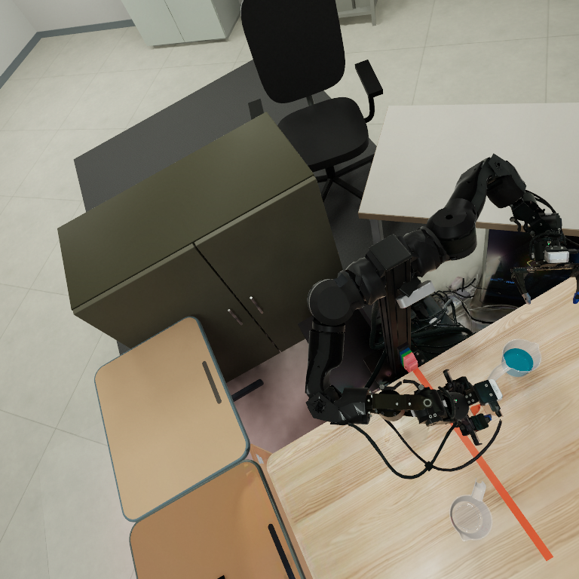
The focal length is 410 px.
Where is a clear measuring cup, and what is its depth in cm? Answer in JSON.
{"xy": [516, 359], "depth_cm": 116.6}
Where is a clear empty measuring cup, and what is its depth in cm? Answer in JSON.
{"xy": [473, 520], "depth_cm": 104.4}
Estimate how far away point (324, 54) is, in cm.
214.0
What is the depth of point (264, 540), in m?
1.143
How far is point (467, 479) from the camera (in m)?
1.091
